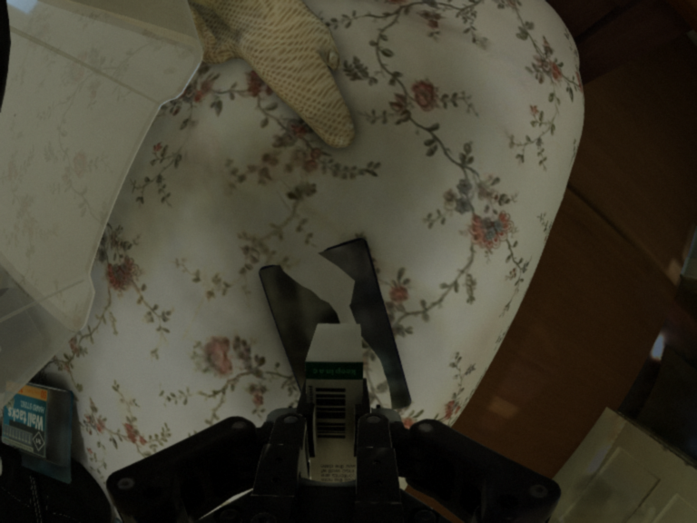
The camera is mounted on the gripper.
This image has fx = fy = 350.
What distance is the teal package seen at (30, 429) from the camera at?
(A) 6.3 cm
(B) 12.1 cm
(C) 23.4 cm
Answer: C
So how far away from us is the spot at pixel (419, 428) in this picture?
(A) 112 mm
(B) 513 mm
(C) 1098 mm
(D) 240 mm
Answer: A
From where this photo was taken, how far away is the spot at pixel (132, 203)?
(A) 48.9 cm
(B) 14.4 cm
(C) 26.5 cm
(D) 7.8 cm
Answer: C
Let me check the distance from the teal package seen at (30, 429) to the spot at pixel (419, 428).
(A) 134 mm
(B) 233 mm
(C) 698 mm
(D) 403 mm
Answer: D
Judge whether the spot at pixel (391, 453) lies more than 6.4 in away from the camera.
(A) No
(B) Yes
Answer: A
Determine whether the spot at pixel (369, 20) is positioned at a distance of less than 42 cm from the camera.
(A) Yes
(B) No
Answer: A
